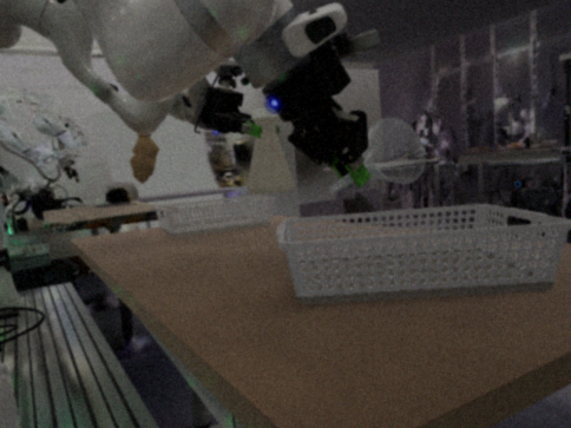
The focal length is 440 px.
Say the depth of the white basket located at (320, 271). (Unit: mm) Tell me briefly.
476 mm from the camera.
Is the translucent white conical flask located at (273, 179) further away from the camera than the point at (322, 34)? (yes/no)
Yes
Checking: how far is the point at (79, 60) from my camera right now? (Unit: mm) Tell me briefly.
Its depth is about 920 mm.
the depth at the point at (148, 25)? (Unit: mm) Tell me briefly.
I'd say 398 mm.
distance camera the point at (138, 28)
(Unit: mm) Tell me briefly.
Roughly 401 mm from the viewpoint.
